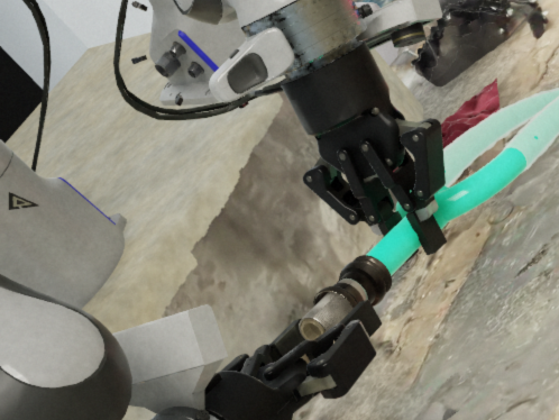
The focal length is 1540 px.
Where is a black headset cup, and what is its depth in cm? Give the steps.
Location: (351, 270)
Edge pixels: (343, 267), (384, 294)
Size in the image = sqrt((384 - 343)**2 + (294 - 267)**2) = 49 px
Real size ~ 3.7 cm
Depth = focal length * real size / size in the image = 1540 * 3.7 / 49 = 116.3 cm
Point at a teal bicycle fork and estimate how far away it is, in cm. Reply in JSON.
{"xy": [470, 144], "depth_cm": 139.9}
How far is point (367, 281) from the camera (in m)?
1.166
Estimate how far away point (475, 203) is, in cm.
125.1
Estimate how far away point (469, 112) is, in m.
1.721
